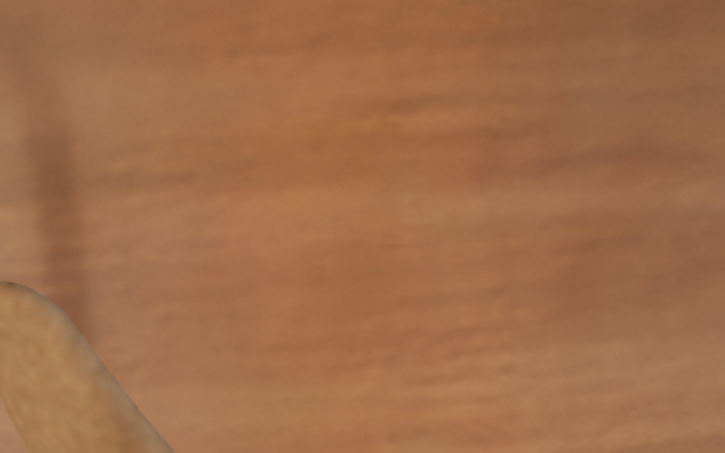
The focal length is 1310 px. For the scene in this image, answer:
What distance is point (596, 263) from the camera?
24.5 cm

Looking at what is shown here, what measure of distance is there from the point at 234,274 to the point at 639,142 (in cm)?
7.8

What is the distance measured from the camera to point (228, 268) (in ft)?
0.802

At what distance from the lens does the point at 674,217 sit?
0.799ft

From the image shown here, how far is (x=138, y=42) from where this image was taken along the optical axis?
0.771 feet

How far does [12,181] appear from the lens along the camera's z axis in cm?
24.0

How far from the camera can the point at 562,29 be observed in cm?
23.6

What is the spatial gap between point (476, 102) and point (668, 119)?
35 millimetres

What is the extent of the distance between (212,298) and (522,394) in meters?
0.061

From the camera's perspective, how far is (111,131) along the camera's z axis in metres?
0.239

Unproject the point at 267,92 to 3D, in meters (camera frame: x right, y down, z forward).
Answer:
(-0.017, -0.024, 0.237)

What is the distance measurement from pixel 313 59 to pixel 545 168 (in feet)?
0.153

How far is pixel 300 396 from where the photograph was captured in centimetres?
25.0

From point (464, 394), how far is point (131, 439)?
5.93 inches

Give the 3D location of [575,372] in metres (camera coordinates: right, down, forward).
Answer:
(0.040, 0.027, 0.250)

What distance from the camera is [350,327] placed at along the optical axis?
9.74 inches

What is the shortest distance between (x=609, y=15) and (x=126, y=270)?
0.327 feet

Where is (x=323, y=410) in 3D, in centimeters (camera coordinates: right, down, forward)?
(-0.8, 3.5, 25.1)
